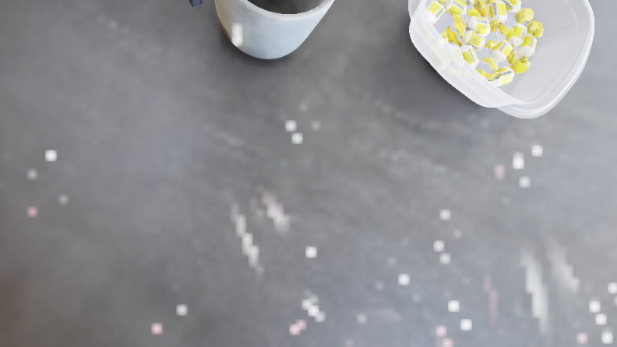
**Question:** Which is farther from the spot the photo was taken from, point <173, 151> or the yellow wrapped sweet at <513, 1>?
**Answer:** The yellow wrapped sweet at <513, 1>

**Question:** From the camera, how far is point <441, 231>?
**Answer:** 39.9 centimetres

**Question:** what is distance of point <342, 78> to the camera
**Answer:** 39.5 centimetres

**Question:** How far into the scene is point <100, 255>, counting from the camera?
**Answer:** 33.1 centimetres

